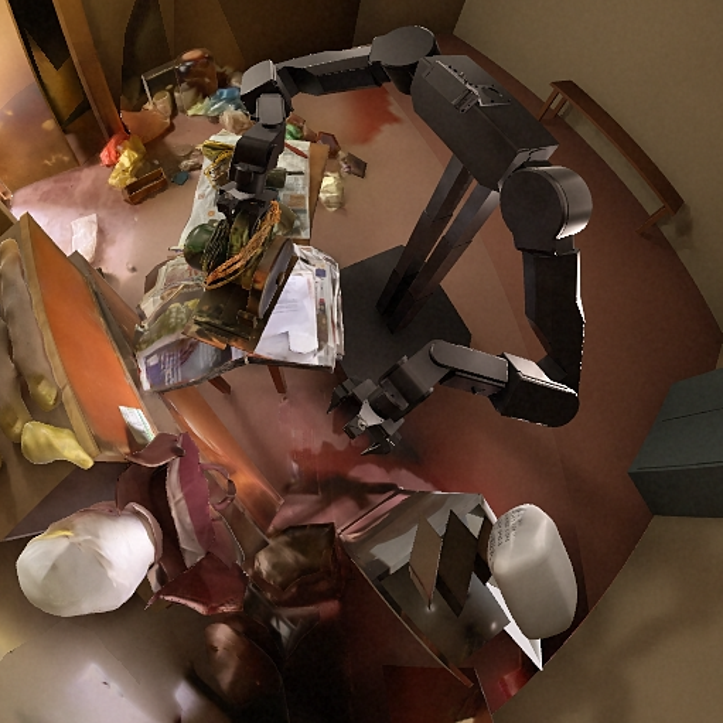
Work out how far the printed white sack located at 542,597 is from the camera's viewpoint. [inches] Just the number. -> 19.3
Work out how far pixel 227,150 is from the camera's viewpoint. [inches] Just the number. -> 38.2
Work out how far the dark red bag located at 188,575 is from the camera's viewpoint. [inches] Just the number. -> 23.5
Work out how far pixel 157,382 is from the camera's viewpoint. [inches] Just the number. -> 33.4
